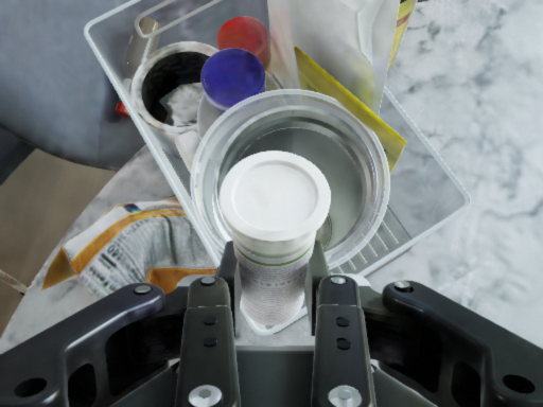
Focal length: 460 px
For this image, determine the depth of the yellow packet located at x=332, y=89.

roughly 27.0 centimetres

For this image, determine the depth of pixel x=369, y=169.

roughly 28.2 centimetres

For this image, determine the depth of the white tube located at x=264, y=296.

roughly 17.4 centimetres

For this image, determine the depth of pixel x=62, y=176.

roughly 123.0 centimetres

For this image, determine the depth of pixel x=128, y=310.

roughly 12.4 centimetres

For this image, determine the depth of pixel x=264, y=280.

roughly 16.1 centimetres

